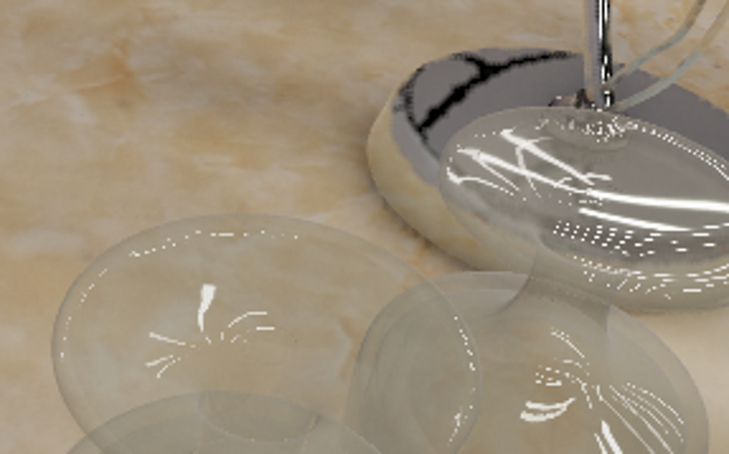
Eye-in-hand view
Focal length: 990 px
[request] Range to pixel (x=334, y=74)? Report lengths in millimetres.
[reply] Looking through the camera, pixel (x=334, y=74) is about 444mm away.
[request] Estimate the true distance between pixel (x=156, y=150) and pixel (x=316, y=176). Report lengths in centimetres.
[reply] The actual distance between pixel (x=156, y=150) and pixel (x=316, y=176) is close to 6.1cm.
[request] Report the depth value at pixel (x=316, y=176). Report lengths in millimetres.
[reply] The camera sees pixel (x=316, y=176) at a depth of 374mm.
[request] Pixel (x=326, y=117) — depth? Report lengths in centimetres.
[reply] Pixel (x=326, y=117) is at a depth of 41.1cm.
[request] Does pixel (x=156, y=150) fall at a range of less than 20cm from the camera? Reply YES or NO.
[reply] NO
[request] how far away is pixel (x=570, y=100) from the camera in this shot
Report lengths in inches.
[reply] The distance from the camera to pixel (x=570, y=100) is 15.2in.
